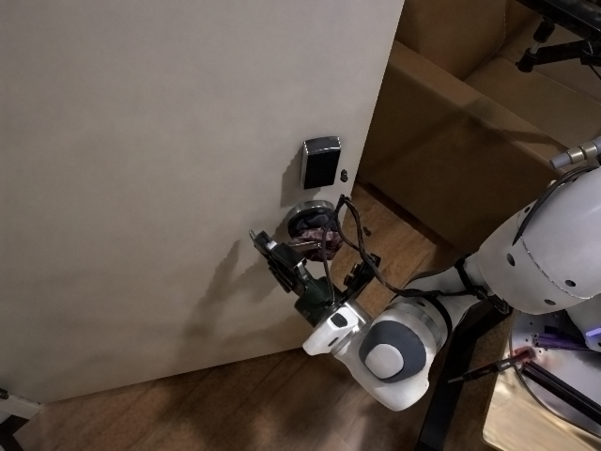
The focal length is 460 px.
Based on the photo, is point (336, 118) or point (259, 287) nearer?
point (336, 118)

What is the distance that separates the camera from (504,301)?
0.499 m

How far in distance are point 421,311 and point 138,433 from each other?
4.032 ft

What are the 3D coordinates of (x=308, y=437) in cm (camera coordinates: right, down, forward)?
(2.6, 69.9, 151.3)

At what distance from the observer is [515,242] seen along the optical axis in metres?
0.465

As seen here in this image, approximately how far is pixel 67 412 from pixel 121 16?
148.4cm

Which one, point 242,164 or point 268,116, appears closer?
point 268,116

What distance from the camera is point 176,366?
148.7 cm

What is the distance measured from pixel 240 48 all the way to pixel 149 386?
1.384 metres

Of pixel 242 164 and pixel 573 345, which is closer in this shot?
pixel 242 164

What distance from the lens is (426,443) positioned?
4.737 feet

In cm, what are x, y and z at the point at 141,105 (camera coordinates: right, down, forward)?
(-18.0, -13.6, 51.9)

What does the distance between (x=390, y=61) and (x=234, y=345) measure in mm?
1008

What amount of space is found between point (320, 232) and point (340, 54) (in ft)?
1.058

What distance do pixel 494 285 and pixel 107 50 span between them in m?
0.466

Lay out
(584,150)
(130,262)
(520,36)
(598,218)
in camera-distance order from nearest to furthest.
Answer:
(598,218)
(584,150)
(130,262)
(520,36)

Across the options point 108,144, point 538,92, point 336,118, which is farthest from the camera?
point 538,92

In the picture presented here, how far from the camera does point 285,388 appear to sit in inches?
62.45

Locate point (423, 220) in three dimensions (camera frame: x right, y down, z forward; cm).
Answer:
(48.8, -2.1, 182.3)

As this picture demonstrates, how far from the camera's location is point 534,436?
86.4 centimetres

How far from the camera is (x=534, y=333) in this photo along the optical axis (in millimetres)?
951

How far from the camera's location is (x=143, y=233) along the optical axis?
0.751 meters

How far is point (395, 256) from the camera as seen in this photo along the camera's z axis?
1.867 metres
